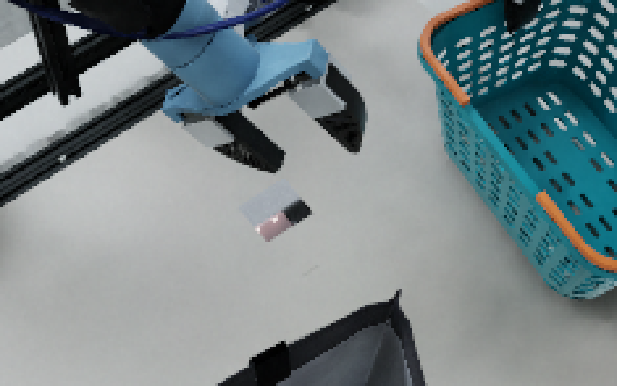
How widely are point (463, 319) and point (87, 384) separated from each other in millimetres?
411

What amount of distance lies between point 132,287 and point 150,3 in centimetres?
44.4

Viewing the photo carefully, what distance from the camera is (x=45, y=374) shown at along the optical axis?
99.8 centimetres

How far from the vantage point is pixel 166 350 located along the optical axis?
1.020m

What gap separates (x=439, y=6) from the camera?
1434mm

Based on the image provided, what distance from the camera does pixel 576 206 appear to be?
44.33 inches

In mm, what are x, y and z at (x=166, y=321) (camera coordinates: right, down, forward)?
(-155, 140, 1037)

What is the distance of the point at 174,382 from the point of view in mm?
1002

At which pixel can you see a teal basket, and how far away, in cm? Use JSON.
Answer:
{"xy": [471, 119], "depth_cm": 98.8}

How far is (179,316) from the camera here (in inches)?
40.99

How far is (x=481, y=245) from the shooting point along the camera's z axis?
1.107 meters

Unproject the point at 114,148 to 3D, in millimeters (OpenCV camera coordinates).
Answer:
(-233, -53, 1147)

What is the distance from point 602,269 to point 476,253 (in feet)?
0.700

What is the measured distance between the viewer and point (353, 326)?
63.3 cm
